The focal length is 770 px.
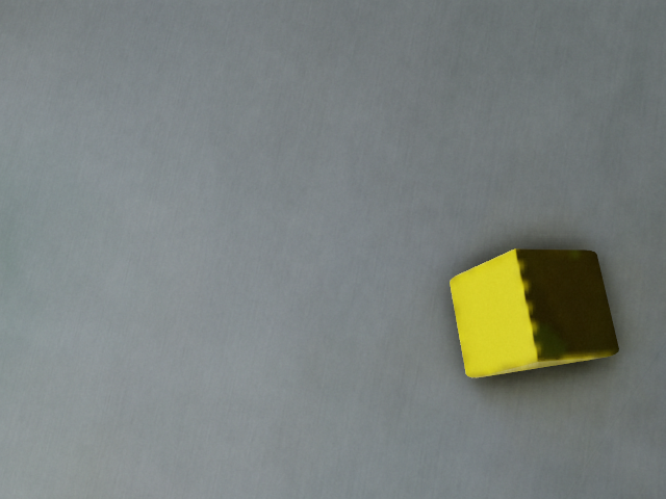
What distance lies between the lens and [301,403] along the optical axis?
220 mm

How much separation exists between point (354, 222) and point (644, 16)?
10.0 centimetres

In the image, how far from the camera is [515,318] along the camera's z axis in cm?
19.0

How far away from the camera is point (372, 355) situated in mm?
217

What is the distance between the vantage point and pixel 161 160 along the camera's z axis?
0.828ft

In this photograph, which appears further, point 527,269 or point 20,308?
point 20,308

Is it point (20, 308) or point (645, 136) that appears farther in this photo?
point (20, 308)

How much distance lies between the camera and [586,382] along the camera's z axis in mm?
198

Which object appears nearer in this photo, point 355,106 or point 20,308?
point 355,106

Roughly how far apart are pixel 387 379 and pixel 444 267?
3.5 centimetres

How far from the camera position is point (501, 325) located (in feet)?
0.640

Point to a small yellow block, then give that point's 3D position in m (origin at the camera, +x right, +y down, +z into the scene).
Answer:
[502, 336], at (0.043, 0.022, 0.195)

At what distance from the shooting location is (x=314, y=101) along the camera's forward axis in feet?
0.789

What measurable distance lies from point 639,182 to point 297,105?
104 millimetres

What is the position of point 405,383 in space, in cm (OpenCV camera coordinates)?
(2.0, 3.7, 21.2)

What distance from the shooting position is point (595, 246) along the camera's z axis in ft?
0.673

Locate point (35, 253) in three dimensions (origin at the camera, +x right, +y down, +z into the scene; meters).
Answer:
(-0.100, 0.001, 0.259)

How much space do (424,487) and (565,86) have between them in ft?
0.385
